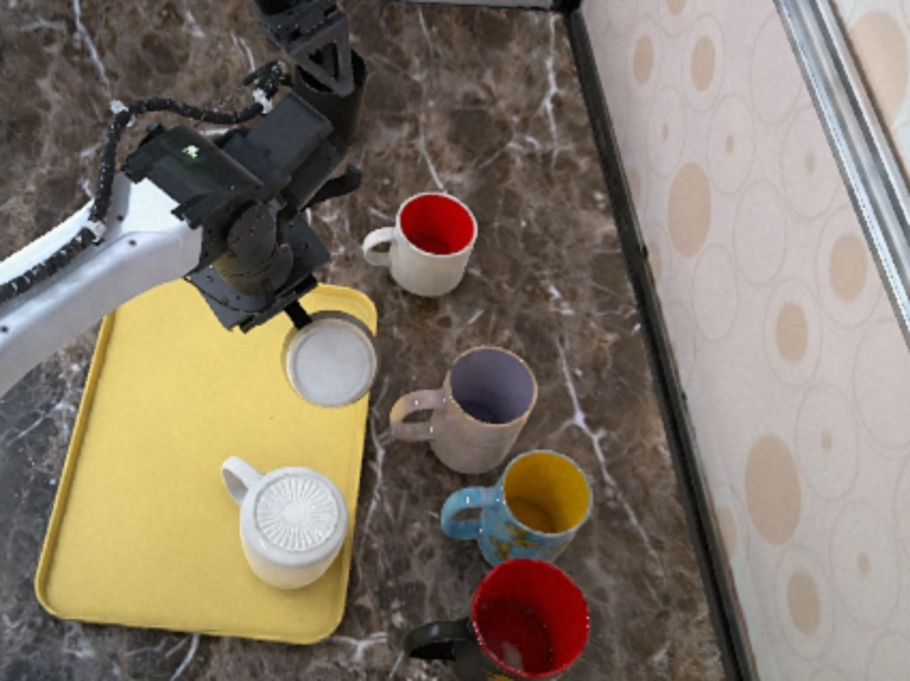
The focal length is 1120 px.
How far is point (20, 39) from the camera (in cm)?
127.5
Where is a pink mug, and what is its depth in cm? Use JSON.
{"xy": [482, 388], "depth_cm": 113.4}
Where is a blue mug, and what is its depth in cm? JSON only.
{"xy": [540, 510], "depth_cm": 111.4}
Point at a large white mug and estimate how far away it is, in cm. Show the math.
Location: (307, 536)
Edge pixels: (278, 469), (311, 582)
Apparent size = sqrt((311 - 278)**2 + (582 - 469)**2) = 118 px
Real size ~ 10.5 cm
Distance from the camera = focal length * real size / apparent size = 1120 * 10.5 / 118 = 99.7 cm
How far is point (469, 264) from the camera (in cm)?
125.7
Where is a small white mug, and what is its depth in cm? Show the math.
Location: (429, 243)
Edge pixels: (396, 282), (457, 199)
Apparent size = sqrt((457 - 396)**2 + (282 - 199)**2) = 103 px
Real size ~ 11.1 cm
Distance from the camera = focal length * real size / apparent size = 1120 * 11.1 / 103 = 120.7 cm
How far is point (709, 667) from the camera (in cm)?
108.1
